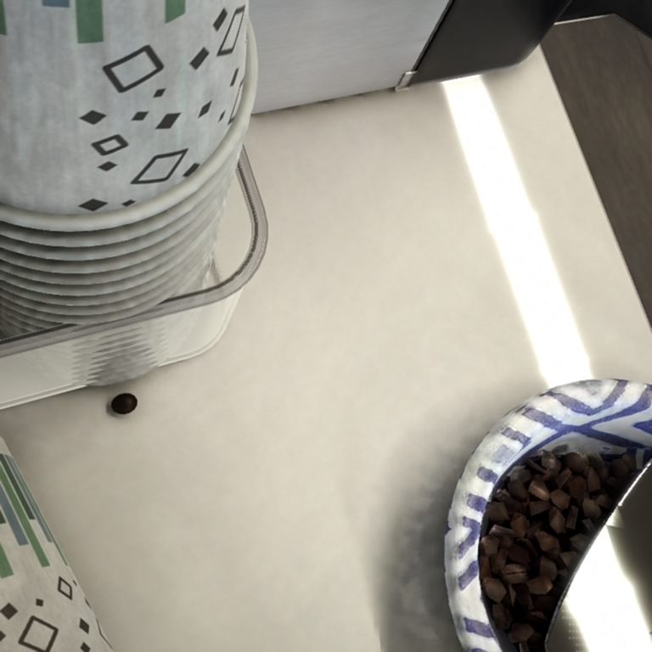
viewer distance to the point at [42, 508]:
13.8 inches.
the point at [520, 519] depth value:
14.7 inches.
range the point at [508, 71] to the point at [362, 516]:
9.1 inches.
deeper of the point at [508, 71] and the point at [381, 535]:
The point at [508, 71].
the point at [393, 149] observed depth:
16.6 inches.
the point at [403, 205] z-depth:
16.4 inches.
